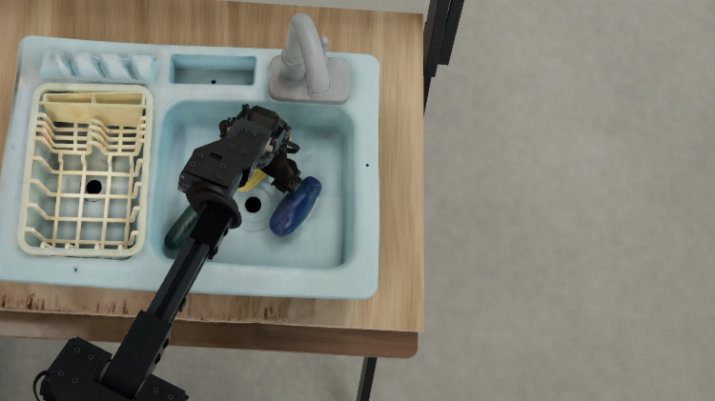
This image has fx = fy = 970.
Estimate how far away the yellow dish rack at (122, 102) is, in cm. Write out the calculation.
Real size ≈ 18.4 cm
Opposite edges: (80, 255), (90, 83)
Size in the image = √((90 - 80)² + (255 - 83)²) = 172 px
Depth = focal length × real size / size in the image = 970 × 18.4 / 172 = 103.8 cm
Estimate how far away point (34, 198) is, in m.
1.02
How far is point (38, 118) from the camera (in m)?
1.02
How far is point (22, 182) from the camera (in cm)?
100.2
